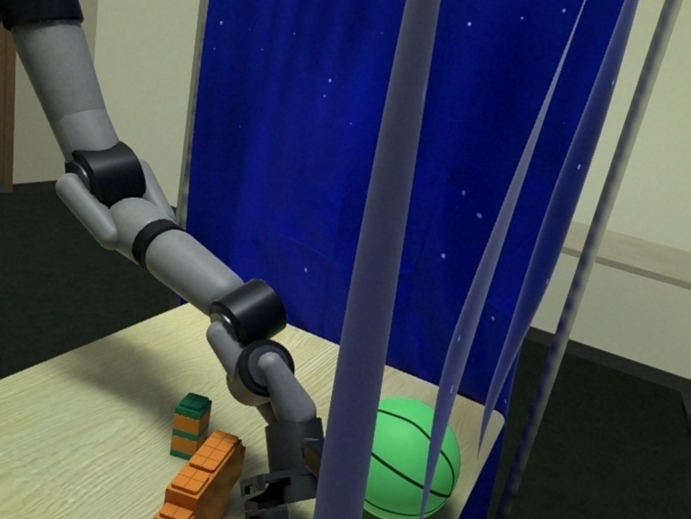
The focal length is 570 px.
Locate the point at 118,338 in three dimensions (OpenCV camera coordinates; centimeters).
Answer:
(-36.2, 12.6, 92.4)

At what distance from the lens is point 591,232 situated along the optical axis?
2.740 feet

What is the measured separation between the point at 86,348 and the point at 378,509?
52.3 centimetres

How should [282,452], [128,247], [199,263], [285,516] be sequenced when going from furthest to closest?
[128,247] > [199,263] > [282,452] > [285,516]

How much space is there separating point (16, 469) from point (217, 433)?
0.740 feet

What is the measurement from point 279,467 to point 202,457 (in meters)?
0.081

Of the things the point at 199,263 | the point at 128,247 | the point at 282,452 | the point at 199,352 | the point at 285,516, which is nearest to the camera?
the point at 285,516

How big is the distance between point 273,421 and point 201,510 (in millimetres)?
101

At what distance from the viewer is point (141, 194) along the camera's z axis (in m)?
0.721

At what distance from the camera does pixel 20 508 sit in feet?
1.900

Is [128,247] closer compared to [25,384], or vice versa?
[128,247]

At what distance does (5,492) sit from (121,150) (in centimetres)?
39.3

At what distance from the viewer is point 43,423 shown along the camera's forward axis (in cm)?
70.4

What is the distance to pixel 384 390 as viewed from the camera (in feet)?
3.039

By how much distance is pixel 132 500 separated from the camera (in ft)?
2.017

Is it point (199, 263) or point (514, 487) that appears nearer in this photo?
point (199, 263)

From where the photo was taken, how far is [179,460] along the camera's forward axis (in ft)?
2.248

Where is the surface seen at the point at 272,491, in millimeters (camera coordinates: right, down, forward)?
(-71, 226, 561)

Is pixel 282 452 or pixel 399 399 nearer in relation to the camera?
pixel 282 452

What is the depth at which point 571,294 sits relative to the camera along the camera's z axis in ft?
2.837

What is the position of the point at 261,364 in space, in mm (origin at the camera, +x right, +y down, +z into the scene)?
(-79, 99, 545)

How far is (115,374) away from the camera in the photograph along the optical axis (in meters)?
0.830

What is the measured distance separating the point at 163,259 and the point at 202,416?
19.0 cm
